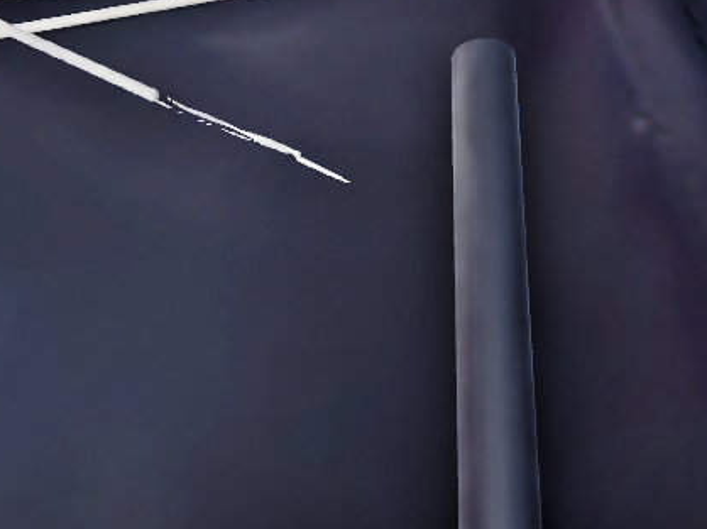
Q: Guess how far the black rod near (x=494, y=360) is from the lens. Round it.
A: 13 centimeters.
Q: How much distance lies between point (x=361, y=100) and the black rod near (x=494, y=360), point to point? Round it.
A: 6 centimeters.
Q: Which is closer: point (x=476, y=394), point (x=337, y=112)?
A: Point (x=476, y=394).
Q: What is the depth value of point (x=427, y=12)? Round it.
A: 18 centimeters.
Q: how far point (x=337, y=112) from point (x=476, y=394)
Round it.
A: 7 centimeters.
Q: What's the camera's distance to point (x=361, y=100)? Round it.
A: 17 centimeters.
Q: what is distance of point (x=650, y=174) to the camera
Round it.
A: 16 centimeters.
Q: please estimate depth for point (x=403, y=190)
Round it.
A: 16 centimeters.
